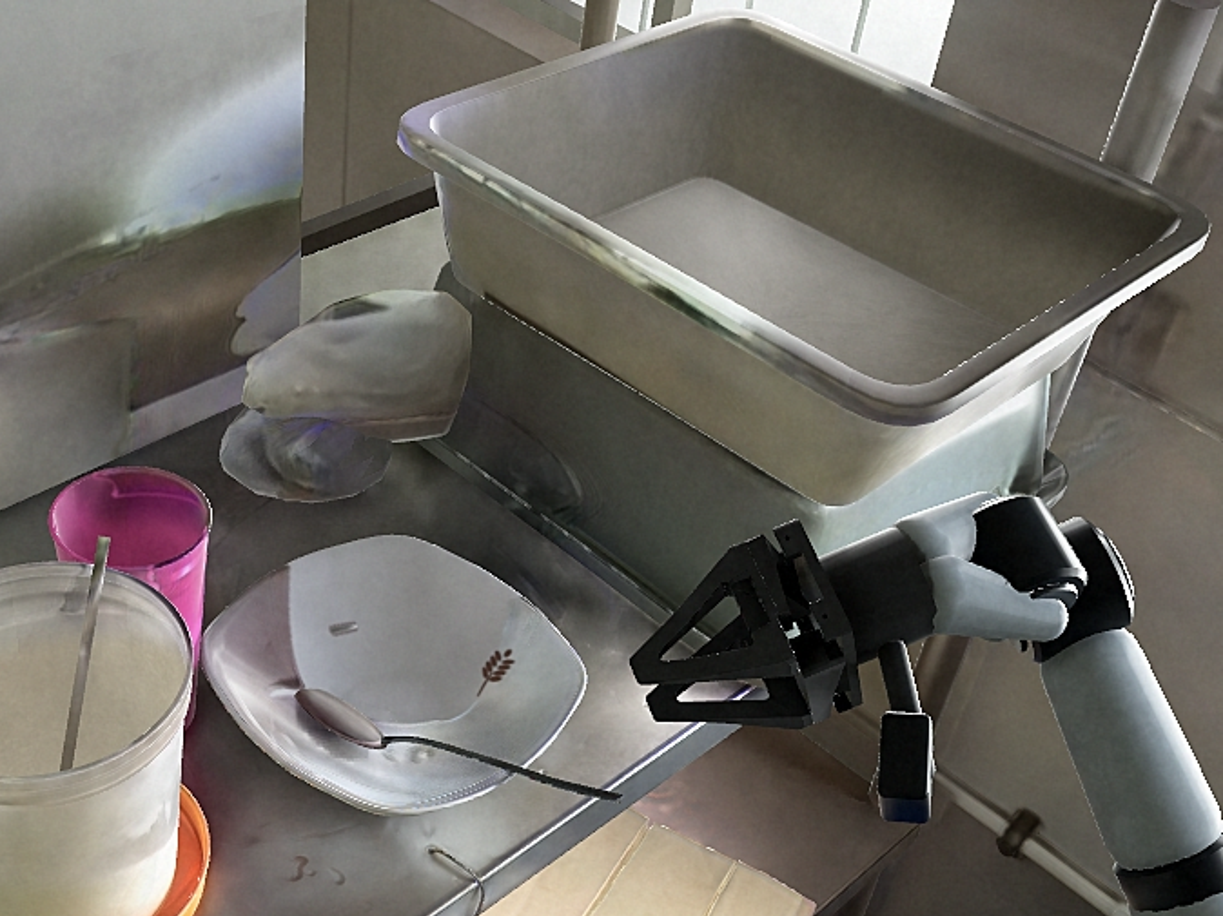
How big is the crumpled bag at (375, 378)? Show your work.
Real size ~ 18.7 cm
Opposite edges: (229, 475), (471, 316)
Size in the image = sqrt((471 - 229)**2 + (475 - 316)**2) = 290 px
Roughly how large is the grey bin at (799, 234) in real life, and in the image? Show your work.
Real size ~ 43.0 cm
Opposite edges: (437, 97), (1050, 372)
Size in the image = sqrt((1050 - 437)**2 + (372 - 97)**2) = 672 px
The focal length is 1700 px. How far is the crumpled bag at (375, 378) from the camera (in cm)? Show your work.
Distance from the camera = focal length * real size / size in the image = 1700 * 18.7 / 290 = 109.6 cm
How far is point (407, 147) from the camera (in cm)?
107.0
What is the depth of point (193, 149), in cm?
105.8
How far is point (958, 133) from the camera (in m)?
1.174
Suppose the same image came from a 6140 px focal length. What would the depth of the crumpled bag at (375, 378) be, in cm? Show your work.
Distance from the camera = focal length * real size / size in the image = 6140 * 18.7 / 290 = 395.9 cm
